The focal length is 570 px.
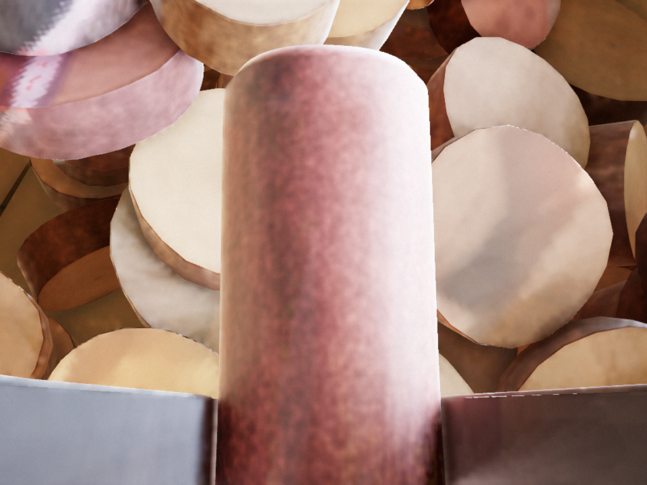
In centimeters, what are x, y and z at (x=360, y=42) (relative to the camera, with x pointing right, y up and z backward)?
(1.1, 5.8, -16.6)

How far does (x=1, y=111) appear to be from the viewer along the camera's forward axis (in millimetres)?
136

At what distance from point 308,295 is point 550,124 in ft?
0.507

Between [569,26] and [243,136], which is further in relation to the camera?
[569,26]

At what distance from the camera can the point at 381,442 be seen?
0.225ft

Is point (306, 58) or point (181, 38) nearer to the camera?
point (306, 58)

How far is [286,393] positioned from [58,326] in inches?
7.24

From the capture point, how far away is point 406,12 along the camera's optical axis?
225 mm

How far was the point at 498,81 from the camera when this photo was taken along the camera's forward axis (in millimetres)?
195

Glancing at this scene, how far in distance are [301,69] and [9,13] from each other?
3.78 inches

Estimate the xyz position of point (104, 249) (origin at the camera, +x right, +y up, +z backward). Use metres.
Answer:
(-0.079, -0.003, -0.204)

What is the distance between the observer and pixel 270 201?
7.5 cm

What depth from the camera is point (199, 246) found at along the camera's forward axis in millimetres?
152

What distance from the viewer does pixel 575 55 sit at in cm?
23.4

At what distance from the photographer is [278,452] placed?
6.8 cm

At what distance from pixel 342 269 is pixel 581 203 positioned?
0.119 meters

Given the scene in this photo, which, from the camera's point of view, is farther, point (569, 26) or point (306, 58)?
point (569, 26)
